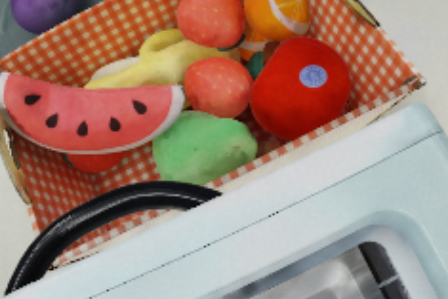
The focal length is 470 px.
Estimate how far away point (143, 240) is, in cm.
16.1
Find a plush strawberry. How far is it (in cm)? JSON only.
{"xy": [208, 6], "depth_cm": 33.0}
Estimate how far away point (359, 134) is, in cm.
16.1
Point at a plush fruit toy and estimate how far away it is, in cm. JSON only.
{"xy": [288, 73], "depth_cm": 30.3}
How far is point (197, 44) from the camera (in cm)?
35.3
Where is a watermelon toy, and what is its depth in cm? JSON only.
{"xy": [27, 107], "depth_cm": 29.8}
